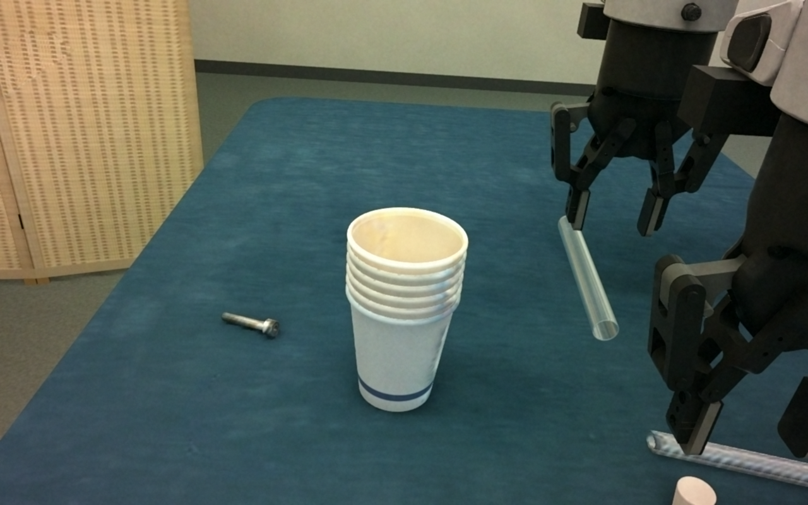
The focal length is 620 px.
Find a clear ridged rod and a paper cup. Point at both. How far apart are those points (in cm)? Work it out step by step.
Clear ridged rod: pixel (793, 475), depth ≈ 38.5 cm
Paper cup: pixel (397, 232), depth ≈ 41.9 cm
Difference across the image ≈ 29.0 cm
Depth difference = 41.9 - 38.5 = 3.4 cm
Straight-line distance = √(difference across the image² + depth difference²) = √(29.0² + 3.4²) = 29.2 cm
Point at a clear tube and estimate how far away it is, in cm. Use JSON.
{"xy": [598, 312], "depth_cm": 50.9}
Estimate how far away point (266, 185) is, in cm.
72.8
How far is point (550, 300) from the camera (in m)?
0.556
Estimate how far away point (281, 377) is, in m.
0.444
